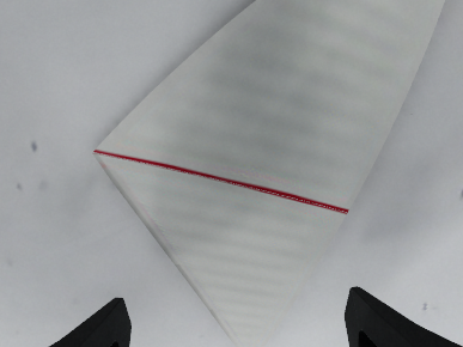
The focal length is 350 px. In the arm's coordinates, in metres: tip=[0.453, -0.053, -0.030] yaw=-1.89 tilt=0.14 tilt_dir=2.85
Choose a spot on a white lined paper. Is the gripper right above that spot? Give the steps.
White lined paper: at (270, 98)
Where the gripper would land: (235, 258)
Gap right in the image ≈ 0.012 m
Gap up in the image ≈ 0.061 m
Image right, in the arm's axes = (cos(yaw), sin(yaw)) = (cos(-1.89), sin(-1.89)) = (-0.314, -0.949)
Image up, in the arm's axes = (-sin(yaw), cos(yaw)) = (0.949, -0.314)
Move = gap right · image right + gap up · image up = 0.012 · (-0.314, -0.949) + 0.061 · (0.949, -0.314) = (0.054, -0.031) m
New position = tip + move = (0.453, -0.053) + (0.054, -0.031) = (0.507, -0.084) m
Distance to move = √(0.054² + (-0.031)²) = 0.062 m
Lined up (within 0.02 m)? 0.062 ≥ 0.02, so no
